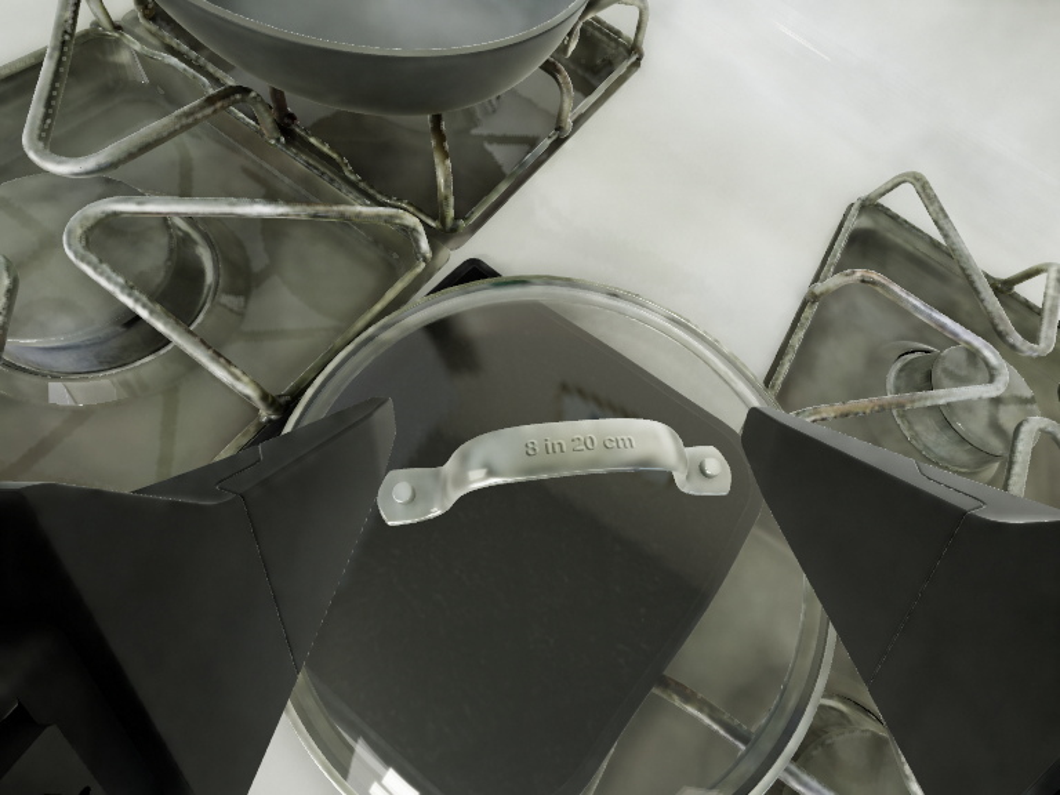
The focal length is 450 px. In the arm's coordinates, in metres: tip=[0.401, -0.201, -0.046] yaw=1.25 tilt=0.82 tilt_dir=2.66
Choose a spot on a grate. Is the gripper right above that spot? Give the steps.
Grate: pixel (69, 15)
Where the gripper would land: (557, 435)
Offset right in the image ≈ -0.206 m
Offset up in the image ≈ 0.186 m
Image right, in the arm's axes = (cos(yaw), sin(yaw)) = (cos(1.25), sin(1.25)) = (0.315, 0.949)
Image up, in the arm's axes = (-sin(yaw), cos(yaw)) = (-0.949, 0.315)
Move = offset right × image right + offset up × image up = -0.206 × (0.315, 0.949) + 0.186 × (-0.949, 0.315) = (-0.241, -0.137) m
New position = tip + move = (0.401, -0.201) + (-0.241, -0.137) = (0.160, -0.338) m
Length of the move = √((-0.241)² + (-0.137)²) = 0.277 m
Lined up (within 0.02 m)? 0.277 ≥ 0.02, so no
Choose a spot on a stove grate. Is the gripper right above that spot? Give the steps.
Stove grate: pixel (445, 184)
Where the gripper would land: (557, 435)
Offset right in the image ≈ -0.041 m
Offset up in the image ≈ 0.130 m
Image right, in the arm's axes = (cos(yaw), sin(yaw)) = (cos(1.25), sin(1.25)) = (0.315, 0.949)
Image up, in the arm's axes = (-sin(yaw), cos(yaw)) = (-0.949, 0.315)
Move = offset right × image right + offset up × image up = -0.041 × (0.315, 0.949) + 0.130 × (-0.949, 0.315) = (-0.136, 0.002) m
New position = tip + move = (0.401, -0.201) + (-0.136, 0.002) = (0.265, -0.199) m
Length of the move = √((-0.136)² + 0.002²) = 0.136 m
Lined up (within 0.02 m)? 0.136 ≥ 0.02, so no
